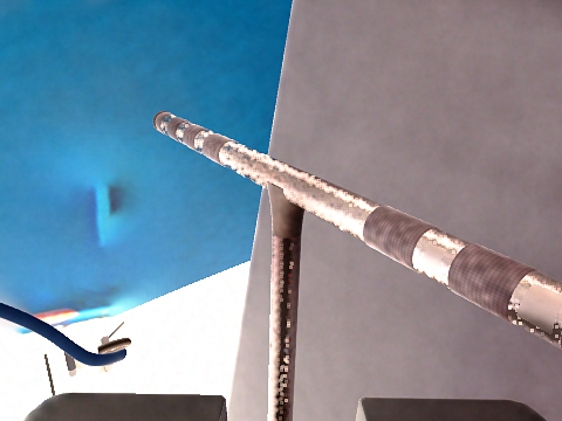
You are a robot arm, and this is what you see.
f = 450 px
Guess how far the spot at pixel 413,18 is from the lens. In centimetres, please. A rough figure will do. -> Roughly 13 centimetres.
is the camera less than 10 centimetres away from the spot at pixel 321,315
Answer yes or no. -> no
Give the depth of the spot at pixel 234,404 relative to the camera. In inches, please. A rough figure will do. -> It's about 12 inches away.
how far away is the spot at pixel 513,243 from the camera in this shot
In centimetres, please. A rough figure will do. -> 11 centimetres from the camera.
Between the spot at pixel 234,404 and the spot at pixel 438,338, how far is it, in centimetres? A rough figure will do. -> 21 centimetres
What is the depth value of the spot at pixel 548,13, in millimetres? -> Depth: 95 millimetres.
